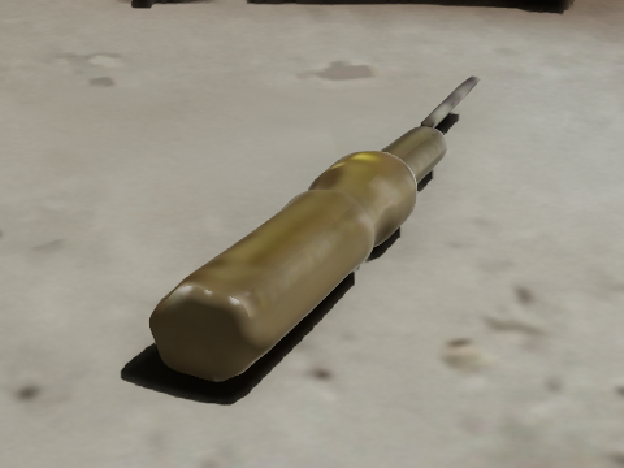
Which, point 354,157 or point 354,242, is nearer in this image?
point 354,242

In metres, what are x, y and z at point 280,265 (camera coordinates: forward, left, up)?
(0.298, 0.005, -0.005)

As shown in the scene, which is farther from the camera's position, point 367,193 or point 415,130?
point 415,130

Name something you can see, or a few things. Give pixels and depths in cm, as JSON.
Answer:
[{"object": "yellow screwdriver", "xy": [246, 284], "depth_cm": 29.0}]

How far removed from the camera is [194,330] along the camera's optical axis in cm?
29.1

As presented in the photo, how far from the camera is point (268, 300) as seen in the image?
291 millimetres

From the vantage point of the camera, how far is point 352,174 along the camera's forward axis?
0.334 meters

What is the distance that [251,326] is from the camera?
287 millimetres

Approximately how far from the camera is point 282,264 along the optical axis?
0.979ft

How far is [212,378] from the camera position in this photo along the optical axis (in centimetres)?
29.4

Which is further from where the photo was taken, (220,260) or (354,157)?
(354,157)

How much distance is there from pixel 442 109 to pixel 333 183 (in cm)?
5.1

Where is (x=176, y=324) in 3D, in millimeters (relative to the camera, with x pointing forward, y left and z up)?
(292, 23, -15)

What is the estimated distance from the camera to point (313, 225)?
313 mm

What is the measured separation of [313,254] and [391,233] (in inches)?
1.36

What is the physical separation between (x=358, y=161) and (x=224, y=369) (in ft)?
0.208

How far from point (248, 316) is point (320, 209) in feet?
0.127

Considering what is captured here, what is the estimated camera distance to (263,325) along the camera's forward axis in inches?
11.38
